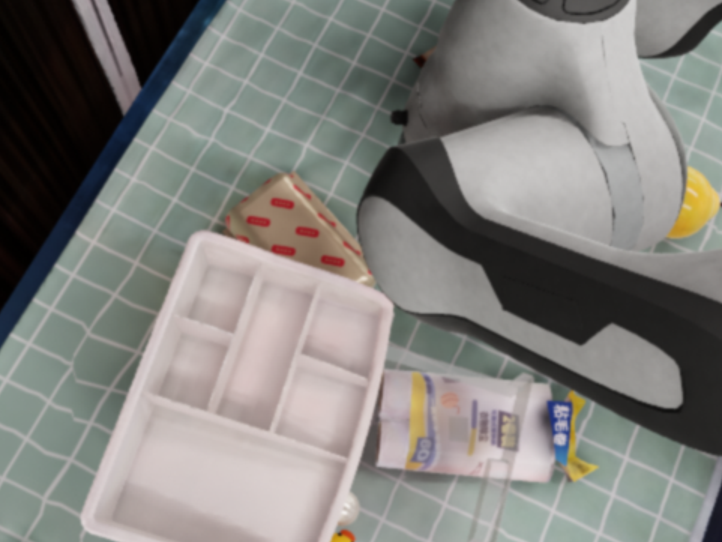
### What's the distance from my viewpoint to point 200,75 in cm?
89.7

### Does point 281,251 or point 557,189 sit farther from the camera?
point 281,251

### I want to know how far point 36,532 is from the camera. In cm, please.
74.5

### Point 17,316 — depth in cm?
80.6

